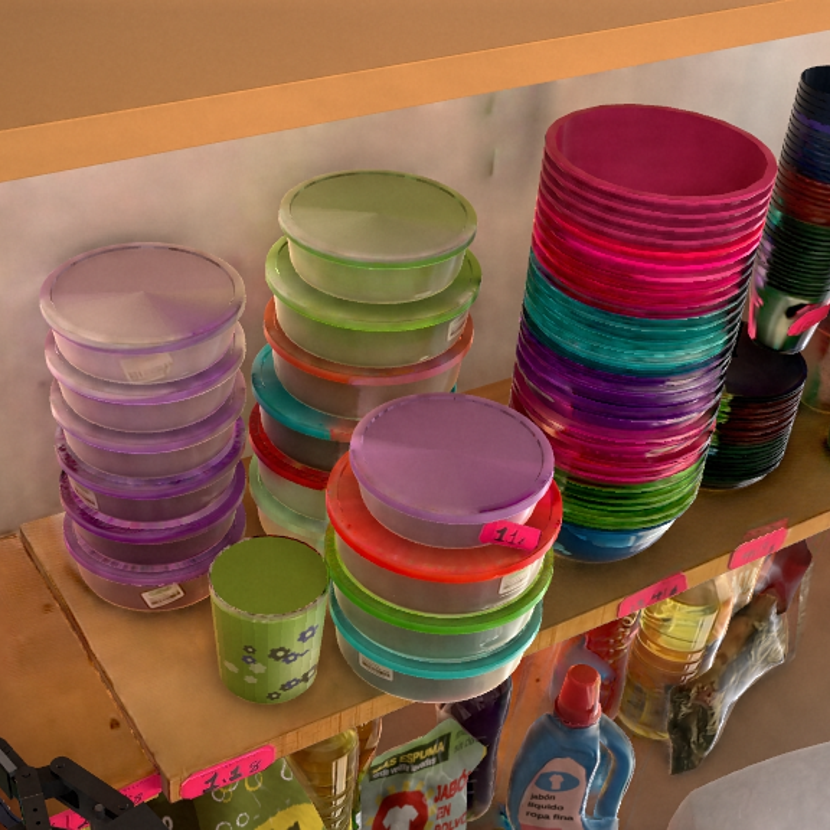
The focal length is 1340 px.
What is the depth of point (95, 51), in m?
0.639
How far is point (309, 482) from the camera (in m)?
0.945
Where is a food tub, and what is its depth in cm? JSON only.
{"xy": [343, 222], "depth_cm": 88.9}
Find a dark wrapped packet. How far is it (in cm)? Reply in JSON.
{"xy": [699, 722], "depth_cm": 133.3}
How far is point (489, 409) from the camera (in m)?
0.890
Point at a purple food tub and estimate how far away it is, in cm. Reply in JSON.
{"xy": [94, 362], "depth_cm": 83.7}
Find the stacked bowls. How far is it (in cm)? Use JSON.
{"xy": [616, 389], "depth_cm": 89.1}
